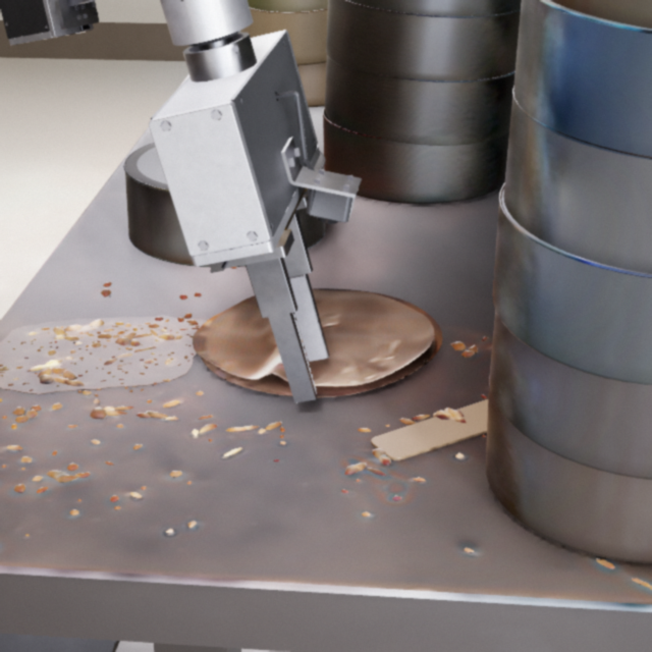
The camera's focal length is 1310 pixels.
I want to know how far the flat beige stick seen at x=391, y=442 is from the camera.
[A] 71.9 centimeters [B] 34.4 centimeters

A

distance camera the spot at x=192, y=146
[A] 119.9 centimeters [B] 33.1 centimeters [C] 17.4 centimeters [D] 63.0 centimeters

D

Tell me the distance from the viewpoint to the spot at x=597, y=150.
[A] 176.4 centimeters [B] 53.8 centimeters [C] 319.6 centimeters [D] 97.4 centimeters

B

